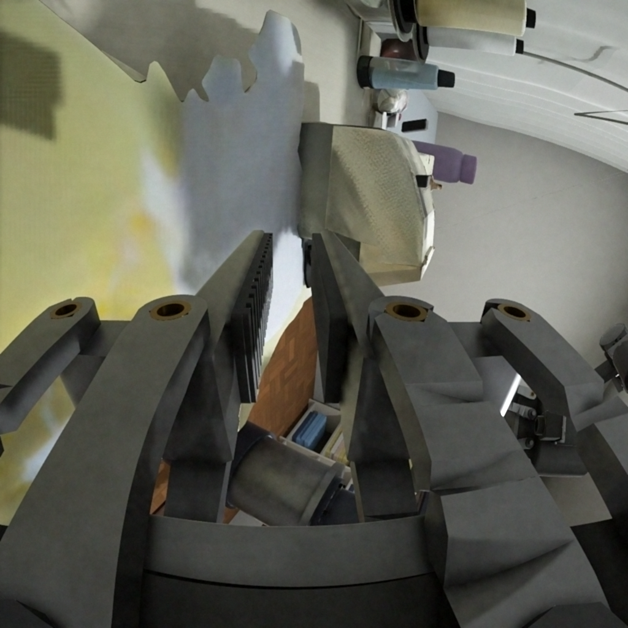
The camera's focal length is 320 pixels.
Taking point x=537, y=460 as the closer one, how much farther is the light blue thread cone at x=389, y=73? 0.221 meters.
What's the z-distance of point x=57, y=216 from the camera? 0.106 meters.
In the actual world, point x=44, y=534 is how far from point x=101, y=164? 0.154 meters.
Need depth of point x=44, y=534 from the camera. 0.012 meters.
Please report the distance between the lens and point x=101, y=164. 0.113 meters.
